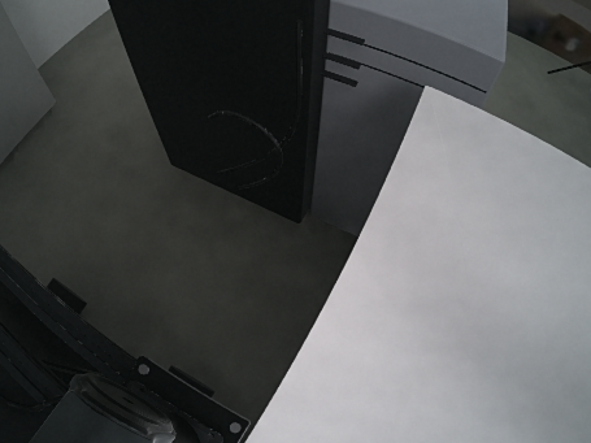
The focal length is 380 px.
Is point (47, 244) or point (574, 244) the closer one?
point (574, 244)

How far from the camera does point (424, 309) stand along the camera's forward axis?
0.355 meters

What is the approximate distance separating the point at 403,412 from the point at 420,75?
0.547 meters

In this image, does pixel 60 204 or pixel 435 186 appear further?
pixel 60 204

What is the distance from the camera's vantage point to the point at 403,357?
33.3 cm

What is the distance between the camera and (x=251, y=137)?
3.095ft

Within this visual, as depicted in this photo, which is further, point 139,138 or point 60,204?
point 139,138

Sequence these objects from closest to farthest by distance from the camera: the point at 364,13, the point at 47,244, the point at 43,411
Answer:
the point at 43,411
the point at 364,13
the point at 47,244

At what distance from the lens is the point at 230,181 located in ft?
3.965

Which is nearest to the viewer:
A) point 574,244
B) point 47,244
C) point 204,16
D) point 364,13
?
point 574,244

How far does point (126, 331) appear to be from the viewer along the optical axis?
1050mm

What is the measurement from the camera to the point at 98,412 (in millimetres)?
128

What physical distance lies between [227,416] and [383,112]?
2.099ft

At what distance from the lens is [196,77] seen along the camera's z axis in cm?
83.4

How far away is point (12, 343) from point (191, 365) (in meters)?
0.763

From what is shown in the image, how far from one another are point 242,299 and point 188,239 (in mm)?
273

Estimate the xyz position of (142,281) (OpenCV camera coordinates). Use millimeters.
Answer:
(-488, 196, 1130)

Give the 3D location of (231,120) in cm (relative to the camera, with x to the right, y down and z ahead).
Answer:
(-15.9, -25.6, 92.0)

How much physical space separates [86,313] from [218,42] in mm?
926

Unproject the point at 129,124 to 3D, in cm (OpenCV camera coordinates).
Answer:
(-69.6, -40.9, 144.0)

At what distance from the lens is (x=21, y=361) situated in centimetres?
30.1

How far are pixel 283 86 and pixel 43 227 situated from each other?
108.3cm

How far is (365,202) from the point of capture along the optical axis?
1.035m
